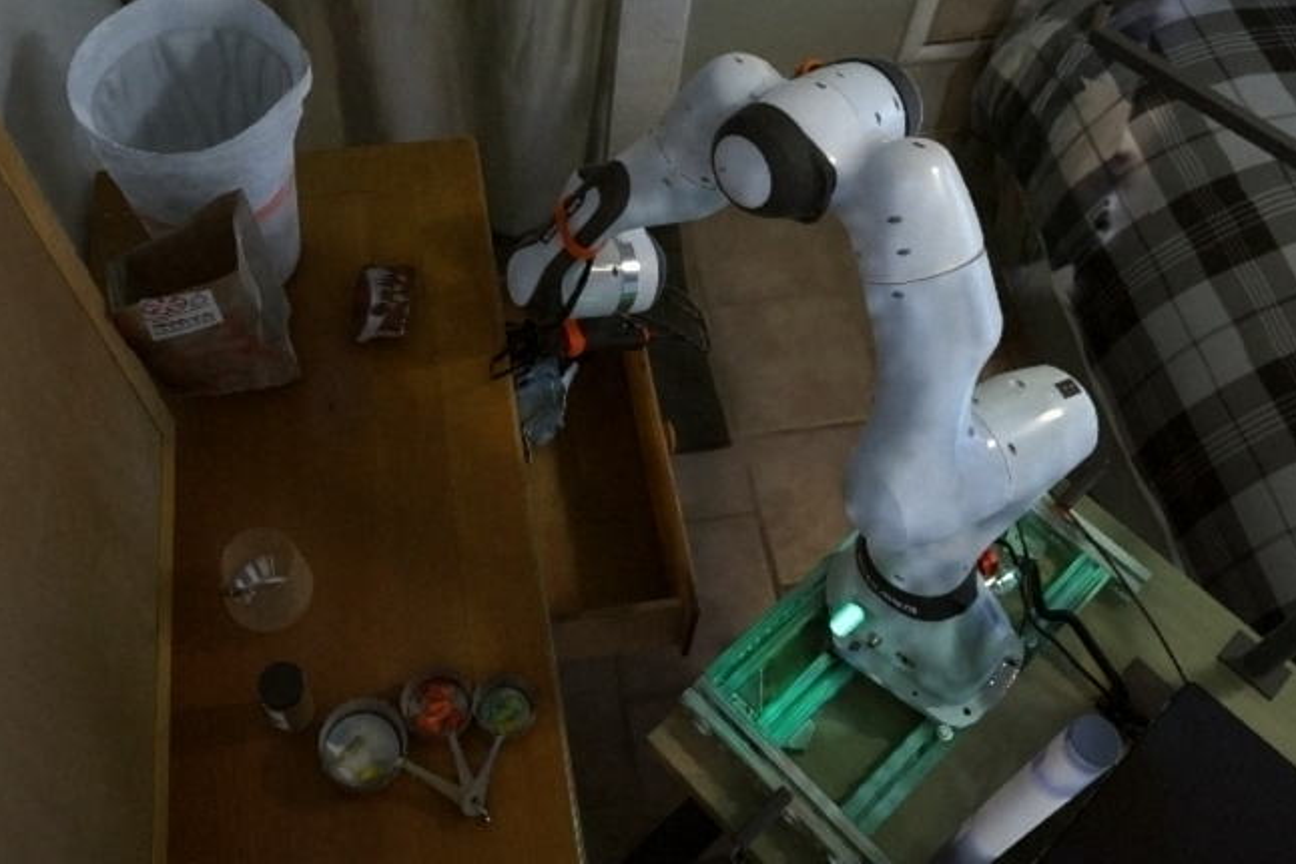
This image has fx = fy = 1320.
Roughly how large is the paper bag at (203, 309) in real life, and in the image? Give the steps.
Real span ≈ 18.3 cm
Endpoints: (124, 341), (276, 280)
Apparent span = sqrt((276 - 124)^2 + (341 - 280)^2) = 164 px
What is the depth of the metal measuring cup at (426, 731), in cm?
128.9
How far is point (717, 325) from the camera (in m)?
2.674
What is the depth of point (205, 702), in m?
1.326
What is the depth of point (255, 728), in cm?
131.4
